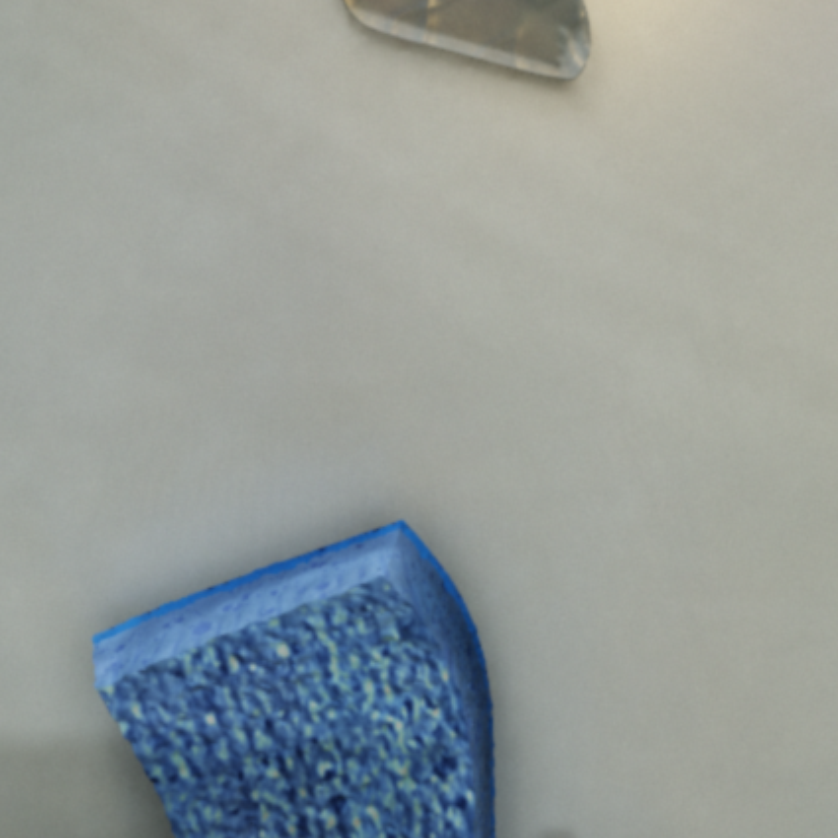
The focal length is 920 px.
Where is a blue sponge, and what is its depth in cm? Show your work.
Position in the image: (261, 681)
Edges: (171, 828), (492, 733)
Apparent size = √((492 - 171)² + (828 - 733)²) = 335 px
Real size ≈ 6.1 cm
Distance = focal length · real size / apparent size = 920 · 6.1 / 335 = 16.8 cm
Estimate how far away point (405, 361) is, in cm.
18.1
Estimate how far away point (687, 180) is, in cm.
18.0
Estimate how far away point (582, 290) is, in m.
0.181
